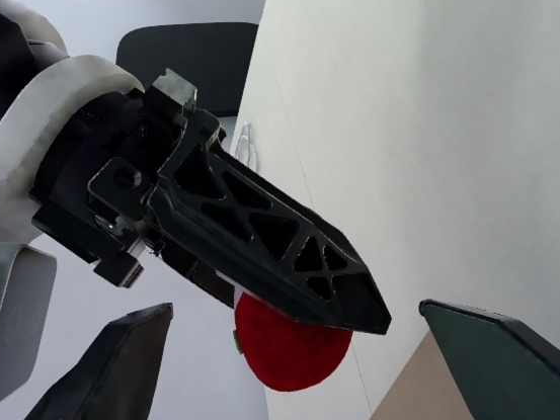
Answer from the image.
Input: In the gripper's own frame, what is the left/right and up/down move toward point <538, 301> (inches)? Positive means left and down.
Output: -5.1, 1.1
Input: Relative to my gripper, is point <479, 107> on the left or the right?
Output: right
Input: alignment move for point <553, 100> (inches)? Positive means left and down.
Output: -5.0, -2.7
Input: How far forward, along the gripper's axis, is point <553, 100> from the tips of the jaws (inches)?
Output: 2.9
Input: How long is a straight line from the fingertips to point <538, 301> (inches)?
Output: 5.6
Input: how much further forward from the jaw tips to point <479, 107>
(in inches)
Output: 4.3
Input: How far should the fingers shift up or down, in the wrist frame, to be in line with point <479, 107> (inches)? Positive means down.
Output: -2.6
